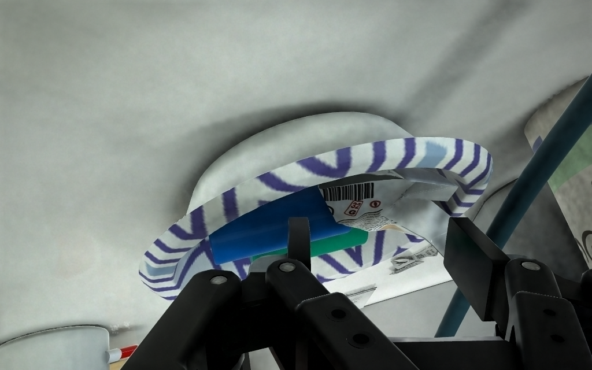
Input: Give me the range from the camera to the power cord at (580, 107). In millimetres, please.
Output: Approximately 126 mm
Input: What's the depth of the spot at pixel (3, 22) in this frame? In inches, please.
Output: Approximately 3.8 in
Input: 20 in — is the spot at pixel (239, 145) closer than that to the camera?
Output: Yes
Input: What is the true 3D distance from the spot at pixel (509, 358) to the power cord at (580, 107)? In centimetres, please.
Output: Approximately 7.9 cm
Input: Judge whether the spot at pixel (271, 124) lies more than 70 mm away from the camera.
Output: Yes
